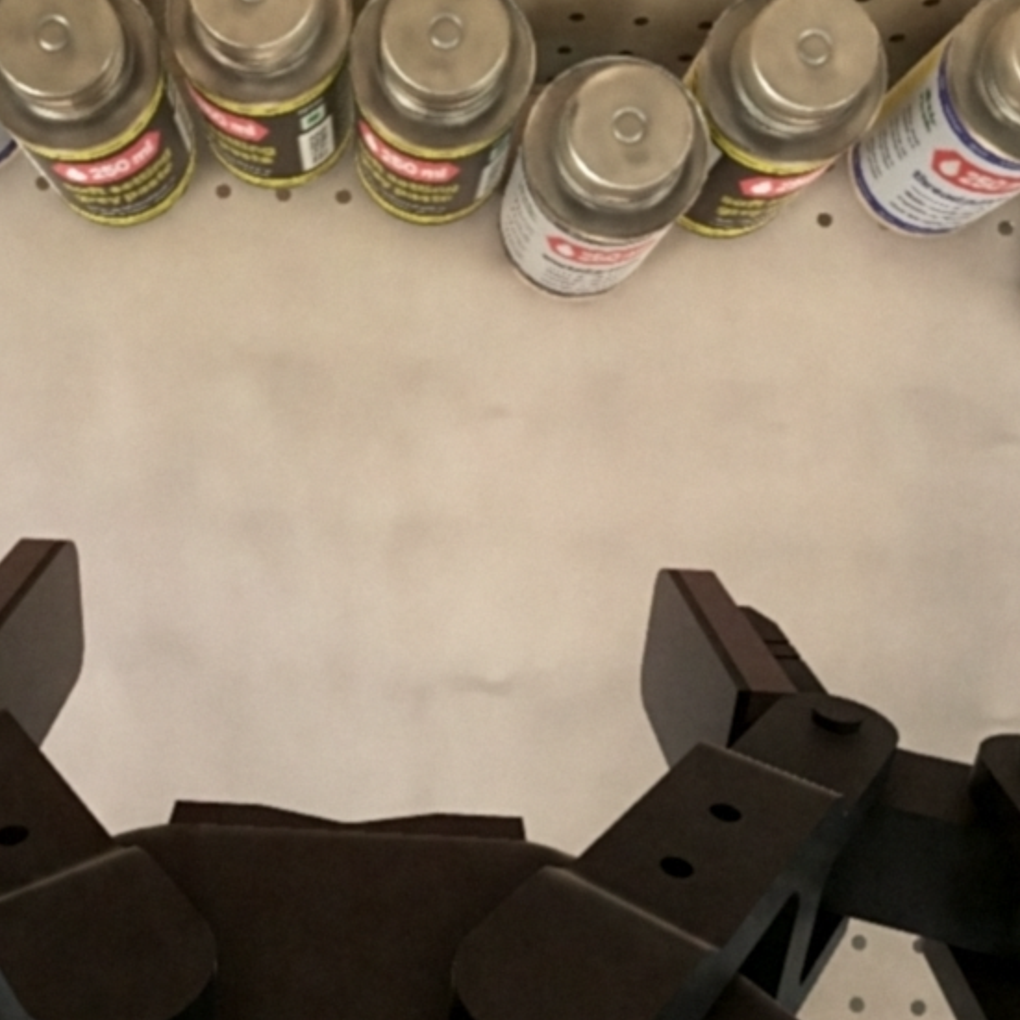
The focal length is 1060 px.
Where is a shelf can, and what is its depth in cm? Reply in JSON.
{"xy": [86, 89], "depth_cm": 35.6}
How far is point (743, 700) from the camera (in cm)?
11.6
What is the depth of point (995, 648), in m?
0.445
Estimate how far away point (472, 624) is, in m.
0.446
